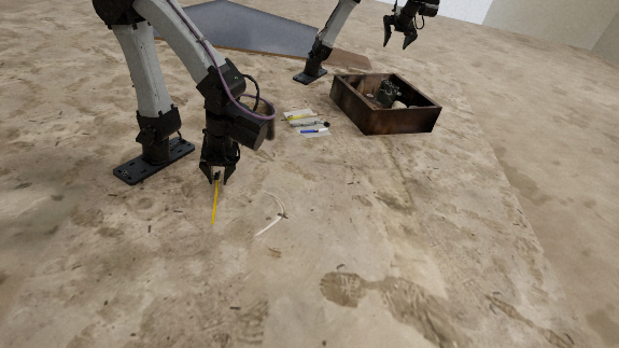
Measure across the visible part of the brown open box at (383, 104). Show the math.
Real span ≈ 36.1 cm
Edge pixels: (336, 104), (440, 104)
Span in the image = 440 − 336 = 104 px
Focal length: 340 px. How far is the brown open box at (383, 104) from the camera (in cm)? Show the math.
Depth = focal length × real span ÷ span in the image = 340 × 36.1 ÷ 104 = 118.0 cm
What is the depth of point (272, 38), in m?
1.748
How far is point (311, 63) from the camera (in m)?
1.402
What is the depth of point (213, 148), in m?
0.747
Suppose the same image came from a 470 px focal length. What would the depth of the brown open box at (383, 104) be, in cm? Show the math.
Depth = focal length × real span ÷ span in the image = 470 × 36.1 ÷ 104 = 163.1 cm
